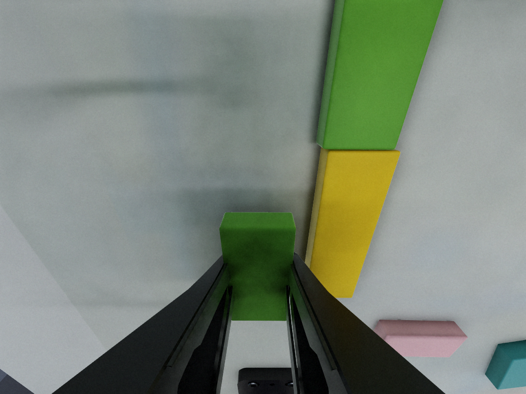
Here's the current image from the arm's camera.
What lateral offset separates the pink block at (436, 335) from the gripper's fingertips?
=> Right: 13.5 cm.
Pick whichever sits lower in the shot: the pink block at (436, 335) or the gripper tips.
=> The pink block at (436, 335).
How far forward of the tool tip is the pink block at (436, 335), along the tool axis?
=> 1.0 cm.
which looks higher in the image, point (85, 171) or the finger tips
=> Point (85, 171).
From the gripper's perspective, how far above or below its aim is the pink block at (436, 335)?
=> Down: 8.6 cm.
